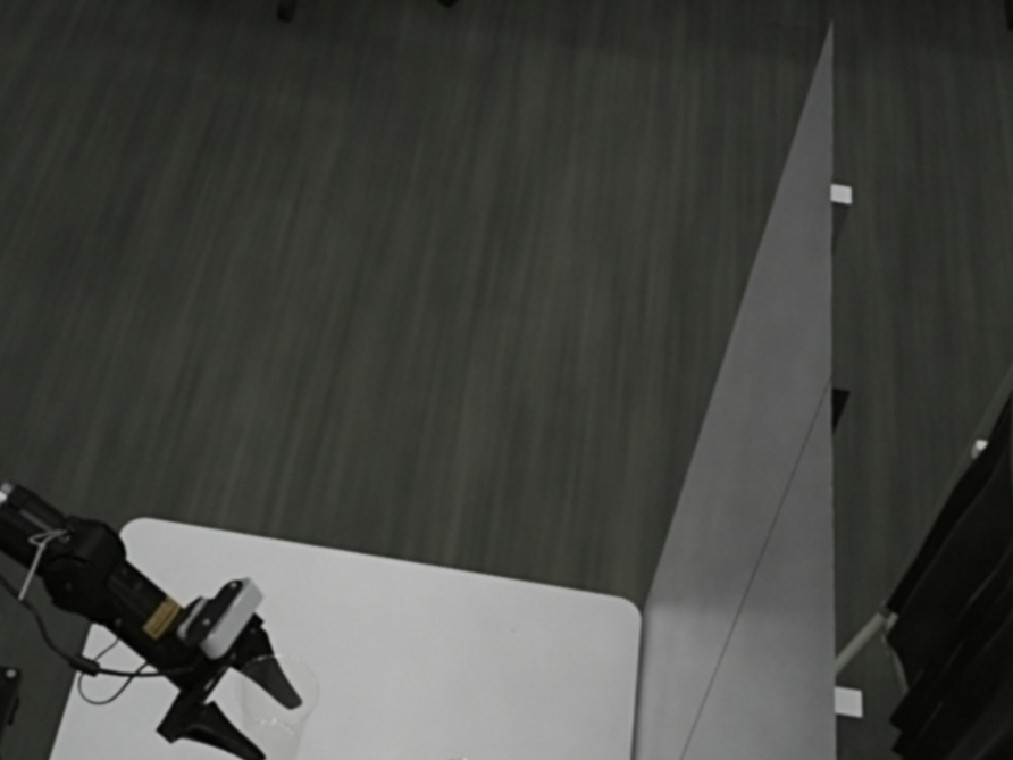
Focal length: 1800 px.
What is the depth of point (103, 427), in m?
3.116
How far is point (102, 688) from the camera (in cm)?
191.1
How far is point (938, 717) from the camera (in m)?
2.242
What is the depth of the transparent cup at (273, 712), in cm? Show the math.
Real size ≈ 6.5 cm
Endpoints: (238, 712), (312, 712)
Size in pixels = 312 - 238 = 74 px
Depth = focal length * real size / size in pixels = 1800 * 6.5 / 74 = 158.1 cm
